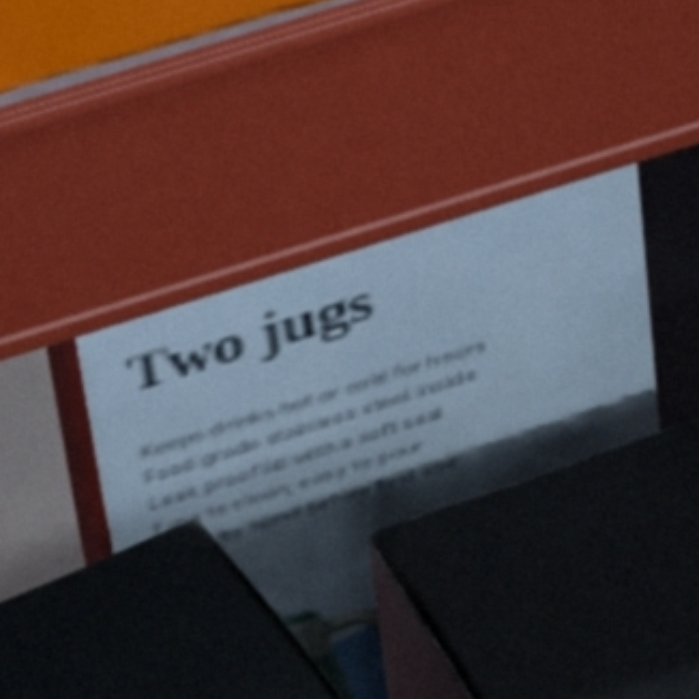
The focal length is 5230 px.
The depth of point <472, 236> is 1167 mm.
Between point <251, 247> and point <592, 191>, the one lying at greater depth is point <592, 191>.
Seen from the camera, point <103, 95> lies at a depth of 870 mm.
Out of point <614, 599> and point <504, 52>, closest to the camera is point <504, 52>.
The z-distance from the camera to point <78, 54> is 906 mm.
